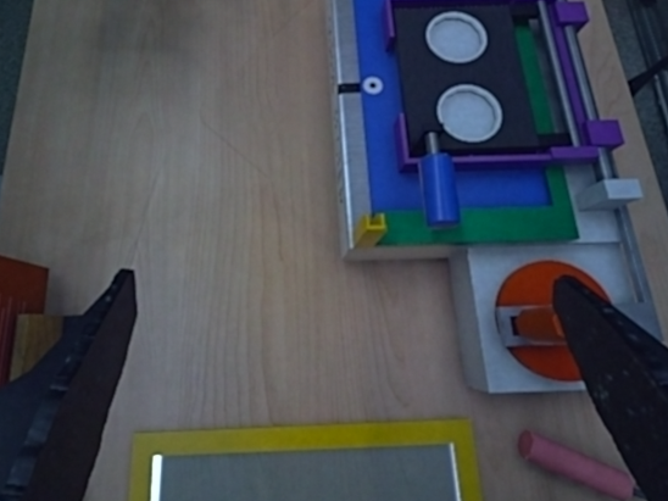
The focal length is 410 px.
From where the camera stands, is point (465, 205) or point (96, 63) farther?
point (96, 63)

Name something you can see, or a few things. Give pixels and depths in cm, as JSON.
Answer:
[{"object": "tester", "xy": [515, 46], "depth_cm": 32.4}, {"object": "awl", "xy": [610, 478], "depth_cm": 32.6}]

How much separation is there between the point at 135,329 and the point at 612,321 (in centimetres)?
33.2

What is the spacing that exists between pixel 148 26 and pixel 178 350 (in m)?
0.323

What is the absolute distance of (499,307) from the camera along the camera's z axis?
30.3 centimetres

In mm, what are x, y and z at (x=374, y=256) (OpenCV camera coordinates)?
(32, 4, 343)

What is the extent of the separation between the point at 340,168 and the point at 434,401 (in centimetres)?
19.8

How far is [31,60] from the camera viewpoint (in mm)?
368

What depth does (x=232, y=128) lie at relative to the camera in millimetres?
373

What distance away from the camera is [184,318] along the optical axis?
33.7cm

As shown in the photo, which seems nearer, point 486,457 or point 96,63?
point 486,457

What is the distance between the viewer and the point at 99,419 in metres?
0.075

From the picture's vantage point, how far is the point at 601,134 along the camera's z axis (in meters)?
0.313

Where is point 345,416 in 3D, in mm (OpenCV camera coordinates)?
(7, 127, 336)

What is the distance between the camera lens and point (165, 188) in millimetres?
356

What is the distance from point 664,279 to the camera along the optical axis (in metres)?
0.382

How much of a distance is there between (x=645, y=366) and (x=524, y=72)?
12.68 inches

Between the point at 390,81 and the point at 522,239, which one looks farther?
the point at 390,81
